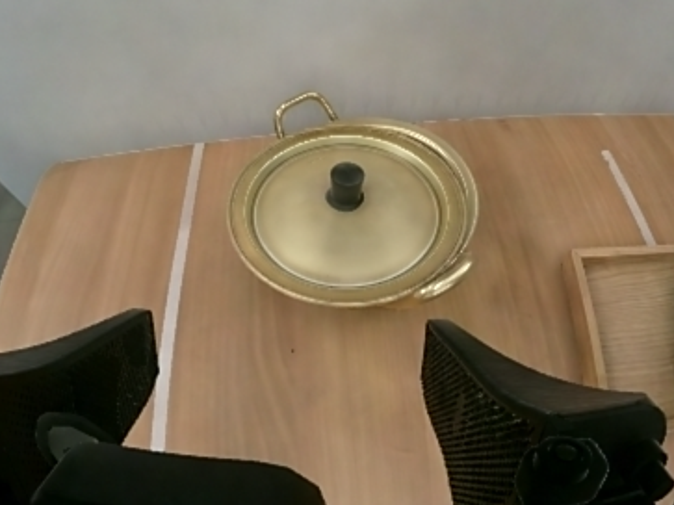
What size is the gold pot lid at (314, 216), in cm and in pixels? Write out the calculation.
Physical size ≈ 16.6 cm
Edges: (226, 216), (465, 216)
Apparent size = 465 - 226 = 239 px
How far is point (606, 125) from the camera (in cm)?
42.6
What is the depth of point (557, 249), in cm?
34.1
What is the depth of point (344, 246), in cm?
27.7
